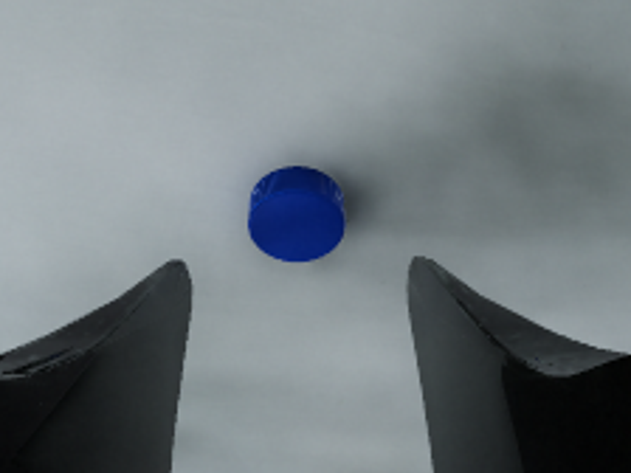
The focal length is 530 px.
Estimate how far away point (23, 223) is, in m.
0.18
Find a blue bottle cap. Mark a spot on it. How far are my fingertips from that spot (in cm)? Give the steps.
Where the fingertips would meet: at (297, 258), depth ≈ 14.4 cm
Blue bottle cap: at (288, 195), depth ≈ 15.4 cm
Ahead = object depth - fingertip depth = 15.4 - 14.4 = 1.0 cm
Right of the fingertips ≈ -0.2 cm
Down from the fingertips ≈ -1.8 cm
Straight-line distance = √(ahead² + right² + down²) = √(1.0² + (-0.2)² + (-1.8)²) = 2.1 cm
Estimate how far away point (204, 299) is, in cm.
20.3
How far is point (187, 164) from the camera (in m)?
0.16
